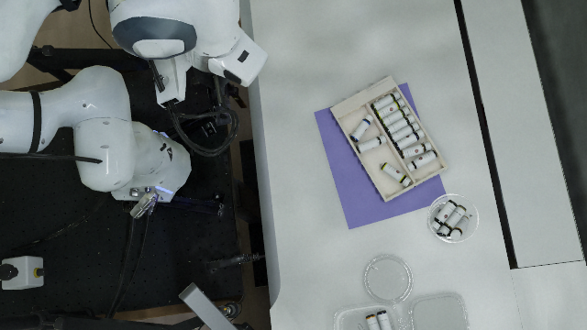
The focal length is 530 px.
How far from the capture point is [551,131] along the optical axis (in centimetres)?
133.5

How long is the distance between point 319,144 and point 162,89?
2.139 feet

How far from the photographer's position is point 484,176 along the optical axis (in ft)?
4.369

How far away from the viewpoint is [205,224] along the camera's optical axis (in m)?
1.361

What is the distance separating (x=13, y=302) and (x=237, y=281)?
1.958 ft

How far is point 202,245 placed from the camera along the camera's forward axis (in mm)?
1349

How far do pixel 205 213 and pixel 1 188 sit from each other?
1.954ft

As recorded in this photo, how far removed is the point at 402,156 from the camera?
52.95 inches

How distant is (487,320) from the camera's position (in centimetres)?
125.7

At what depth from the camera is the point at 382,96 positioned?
55.45 inches

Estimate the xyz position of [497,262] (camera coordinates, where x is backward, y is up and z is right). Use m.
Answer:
(-1.283, -0.235, 0.491)

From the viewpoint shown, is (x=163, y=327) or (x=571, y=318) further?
(x=571, y=318)

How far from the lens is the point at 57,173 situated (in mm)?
1455

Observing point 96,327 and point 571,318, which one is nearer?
point 96,327

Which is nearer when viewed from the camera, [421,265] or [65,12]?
[421,265]

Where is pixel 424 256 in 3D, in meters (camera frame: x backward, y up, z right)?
(-1.308, -0.224, 0.321)

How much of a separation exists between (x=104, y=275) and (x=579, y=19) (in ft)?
4.218
